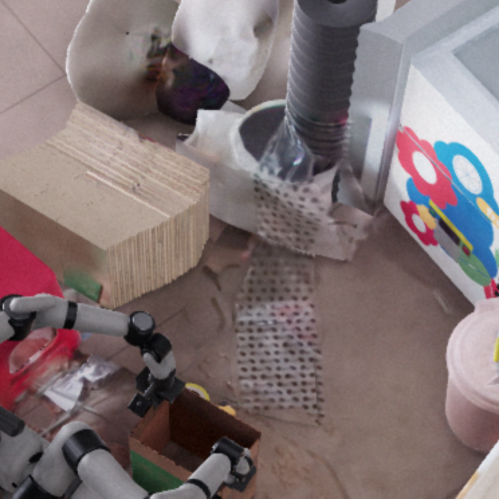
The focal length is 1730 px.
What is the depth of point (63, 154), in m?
4.360
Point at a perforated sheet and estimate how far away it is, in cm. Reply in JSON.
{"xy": [268, 325], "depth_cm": 448.2}
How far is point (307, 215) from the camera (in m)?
4.473
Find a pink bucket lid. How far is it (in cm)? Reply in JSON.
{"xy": [470, 380], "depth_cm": 405.4}
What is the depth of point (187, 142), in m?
4.516
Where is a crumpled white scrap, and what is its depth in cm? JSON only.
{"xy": [95, 370], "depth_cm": 439.3}
